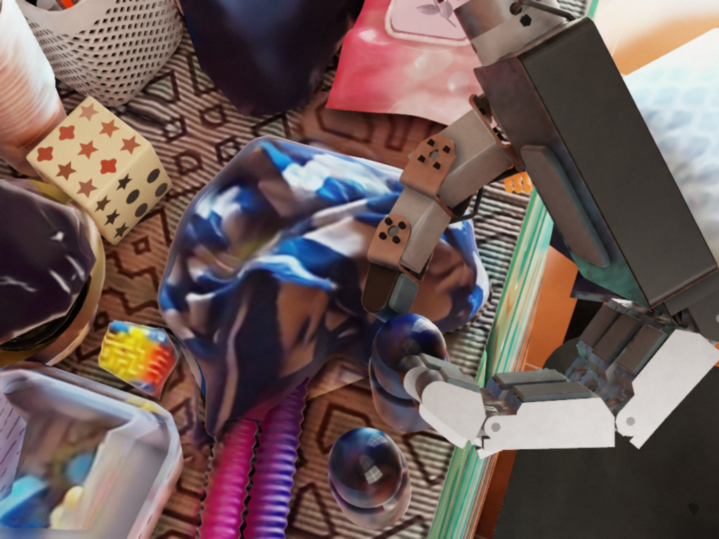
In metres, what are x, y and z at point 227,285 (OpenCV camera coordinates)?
(-0.076, 0.009, 0.609)

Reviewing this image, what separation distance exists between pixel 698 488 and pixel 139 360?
918mm

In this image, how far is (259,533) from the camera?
0.59 meters

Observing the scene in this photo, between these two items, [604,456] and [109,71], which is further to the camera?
[604,456]

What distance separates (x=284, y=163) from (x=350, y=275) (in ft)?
0.28

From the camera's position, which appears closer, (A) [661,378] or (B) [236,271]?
(A) [661,378]

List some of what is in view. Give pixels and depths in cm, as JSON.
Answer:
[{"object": "patterned cube", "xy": [84, 165], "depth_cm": 64.3}, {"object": "light grey perforated basket", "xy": [60, 24], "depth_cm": 62.8}, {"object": "purple ribbed tube", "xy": [268, 519], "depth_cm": 59.1}]

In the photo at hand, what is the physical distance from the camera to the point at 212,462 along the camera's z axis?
610mm

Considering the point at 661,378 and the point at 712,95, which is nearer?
the point at 661,378

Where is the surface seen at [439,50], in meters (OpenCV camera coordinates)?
(0.052, -0.141, 0.680)

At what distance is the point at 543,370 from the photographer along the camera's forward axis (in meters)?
0.51

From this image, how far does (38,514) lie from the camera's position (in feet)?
2.04

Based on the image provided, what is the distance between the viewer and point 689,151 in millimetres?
1213

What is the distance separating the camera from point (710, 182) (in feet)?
3.94

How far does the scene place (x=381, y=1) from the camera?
69.8 cm

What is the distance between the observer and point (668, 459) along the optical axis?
1.33 m

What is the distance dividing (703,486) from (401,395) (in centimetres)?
88.8

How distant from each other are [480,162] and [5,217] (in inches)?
10.92
